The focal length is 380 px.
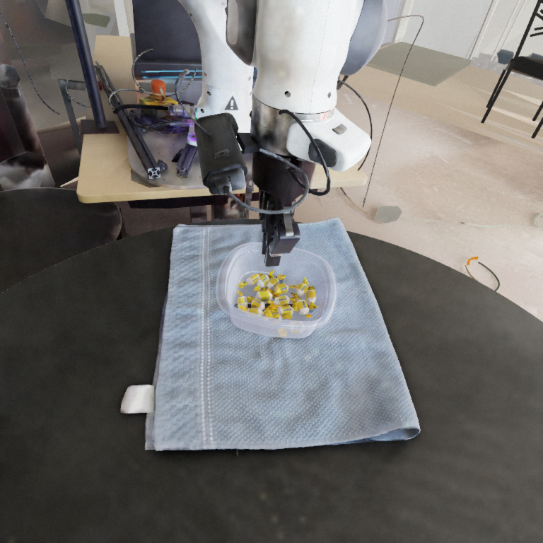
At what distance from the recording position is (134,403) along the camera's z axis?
1.522ft

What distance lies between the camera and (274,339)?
551mm

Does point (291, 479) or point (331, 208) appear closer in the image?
point (291, 479)

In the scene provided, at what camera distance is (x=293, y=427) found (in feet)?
1.52

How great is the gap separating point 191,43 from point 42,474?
108.0 cm

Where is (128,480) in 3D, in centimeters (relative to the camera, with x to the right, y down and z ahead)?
(-15.6, 22.8, 41.2)

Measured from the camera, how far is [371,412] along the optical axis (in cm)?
48.3

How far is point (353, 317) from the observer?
60.0 centimetres

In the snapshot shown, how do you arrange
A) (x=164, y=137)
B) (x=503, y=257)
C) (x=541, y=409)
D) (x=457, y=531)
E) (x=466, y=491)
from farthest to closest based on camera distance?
(x=503, y=257)
(x=164, y=137)
(x=541, y=409)
(x=466, y=491)
(x=457, y=531)

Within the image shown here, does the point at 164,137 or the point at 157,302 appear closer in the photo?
the point at 157,302

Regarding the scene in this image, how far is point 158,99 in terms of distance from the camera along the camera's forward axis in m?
0.99

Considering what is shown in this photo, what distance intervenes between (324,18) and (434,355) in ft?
1.53

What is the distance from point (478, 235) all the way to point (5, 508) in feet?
7.42

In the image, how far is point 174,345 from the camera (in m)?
0.53

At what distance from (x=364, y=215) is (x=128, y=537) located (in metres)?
1.96

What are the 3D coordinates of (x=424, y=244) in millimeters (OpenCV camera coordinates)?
(804, -143, 1988)

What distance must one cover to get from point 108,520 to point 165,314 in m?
0.26

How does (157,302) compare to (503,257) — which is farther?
(503,257)

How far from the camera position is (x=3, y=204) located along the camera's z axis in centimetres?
115.3

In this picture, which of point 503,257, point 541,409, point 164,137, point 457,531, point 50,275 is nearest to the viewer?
point 457,531

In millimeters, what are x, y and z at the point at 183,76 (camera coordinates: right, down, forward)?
(-79, -176, 341)

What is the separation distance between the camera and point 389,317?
614mm

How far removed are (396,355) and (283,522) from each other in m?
0.28
